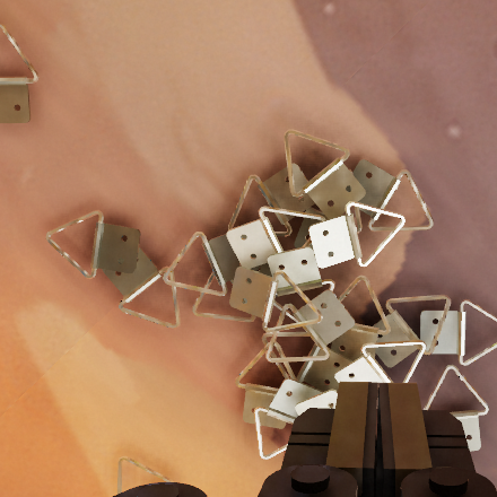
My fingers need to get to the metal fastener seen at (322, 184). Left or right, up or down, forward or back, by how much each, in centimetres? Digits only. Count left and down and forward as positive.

+1.7, -2.9, +12.6

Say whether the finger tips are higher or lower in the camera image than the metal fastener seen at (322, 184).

lower

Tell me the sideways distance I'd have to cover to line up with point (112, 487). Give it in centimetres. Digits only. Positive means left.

+8.9

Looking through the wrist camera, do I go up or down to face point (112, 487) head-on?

down

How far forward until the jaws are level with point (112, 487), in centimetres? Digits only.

13.7

